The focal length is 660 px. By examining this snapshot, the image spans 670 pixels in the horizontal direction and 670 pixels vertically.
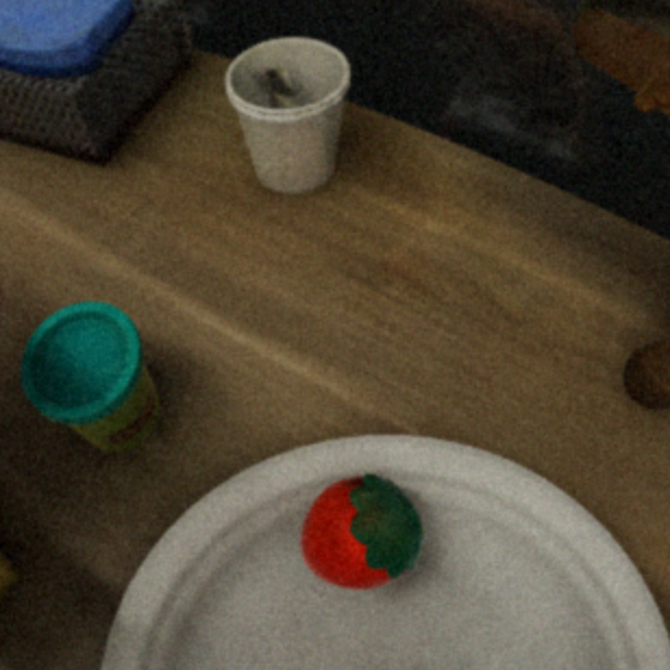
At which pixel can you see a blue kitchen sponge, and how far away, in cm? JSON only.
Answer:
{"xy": [66, 38], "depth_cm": 30.5}

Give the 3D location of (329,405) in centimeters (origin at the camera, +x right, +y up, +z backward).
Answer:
(-0.2, -3.1, -29.0)

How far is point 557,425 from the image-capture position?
0.281 metres

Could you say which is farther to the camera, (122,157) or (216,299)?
(122,157)

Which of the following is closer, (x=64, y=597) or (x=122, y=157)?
(x=64, y=597)

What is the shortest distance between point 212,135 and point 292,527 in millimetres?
237

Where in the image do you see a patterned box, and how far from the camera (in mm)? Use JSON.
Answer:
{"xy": [90, 131], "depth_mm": 340}

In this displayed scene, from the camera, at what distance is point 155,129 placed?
385 millimetres

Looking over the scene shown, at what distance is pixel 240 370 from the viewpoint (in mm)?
301

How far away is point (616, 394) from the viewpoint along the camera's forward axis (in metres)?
0.287

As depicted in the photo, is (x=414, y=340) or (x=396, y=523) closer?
(x=396, y=523)

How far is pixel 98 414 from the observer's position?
23.5cm

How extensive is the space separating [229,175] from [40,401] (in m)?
0.179

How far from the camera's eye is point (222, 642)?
0.783 ft

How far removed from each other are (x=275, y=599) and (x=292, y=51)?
26.5 centimetres

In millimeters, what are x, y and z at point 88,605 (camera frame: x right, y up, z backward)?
(-105, -112, -248)

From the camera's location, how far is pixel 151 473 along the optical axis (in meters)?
0.277

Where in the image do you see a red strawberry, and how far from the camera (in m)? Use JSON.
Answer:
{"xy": [364, 547], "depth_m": 0.215}

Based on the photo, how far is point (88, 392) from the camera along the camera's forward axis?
0.242 meters

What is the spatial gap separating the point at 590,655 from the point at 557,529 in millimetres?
55
